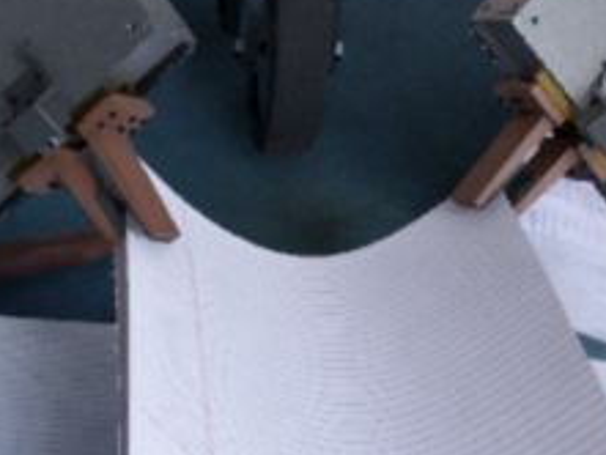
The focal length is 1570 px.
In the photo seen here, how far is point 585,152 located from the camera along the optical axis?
0.855m

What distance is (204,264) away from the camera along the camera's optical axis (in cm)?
80.8

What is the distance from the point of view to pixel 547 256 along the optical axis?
1.168 metres

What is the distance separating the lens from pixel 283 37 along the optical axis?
1279 mm

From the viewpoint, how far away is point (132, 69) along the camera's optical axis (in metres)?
0.759

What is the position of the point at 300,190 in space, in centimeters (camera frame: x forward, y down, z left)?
(135.5, -3.2, 0.3)

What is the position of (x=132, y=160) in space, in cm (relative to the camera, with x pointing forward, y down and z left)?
(77.0, -3.3, 8.4)

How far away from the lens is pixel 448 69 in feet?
5.427

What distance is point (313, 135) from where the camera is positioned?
1326mm

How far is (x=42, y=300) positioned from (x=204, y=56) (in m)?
0.544

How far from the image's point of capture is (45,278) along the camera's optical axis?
1173mm

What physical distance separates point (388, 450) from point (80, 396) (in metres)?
0.223

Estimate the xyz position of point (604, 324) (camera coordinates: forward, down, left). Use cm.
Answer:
(117.2, 7.1, -21.9)

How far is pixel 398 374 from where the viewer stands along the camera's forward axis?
763mm
